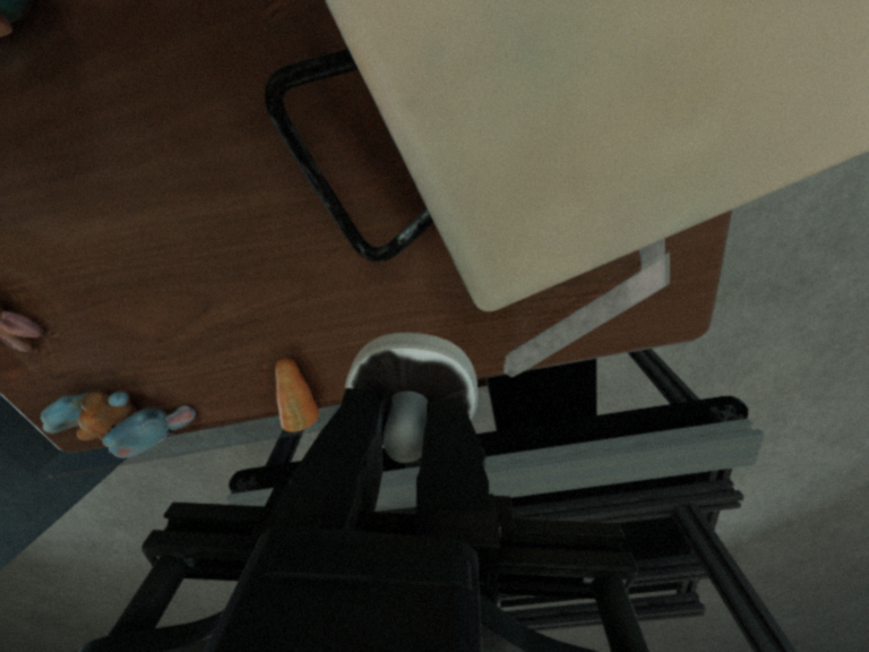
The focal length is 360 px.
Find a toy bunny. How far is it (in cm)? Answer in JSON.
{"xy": [10, 332], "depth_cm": 26.5}
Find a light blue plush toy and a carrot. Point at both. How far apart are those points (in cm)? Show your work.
Light blue plush toy: pixel (111, 429), depth ≈ 28.9 cm
Carrot: pixel (293, 410), depth ≈ 28.5 cm
Difference across the image ≈ 14.9 cm
Depth difference = 28.9 - 28.5 = 0.4 cm
Total distance = √(difference across the image² + depth difference²) = √(14.9² + 0.4²) = 14.9 cm
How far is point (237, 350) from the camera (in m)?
0.289
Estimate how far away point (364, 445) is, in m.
0.085
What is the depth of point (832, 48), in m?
0.111
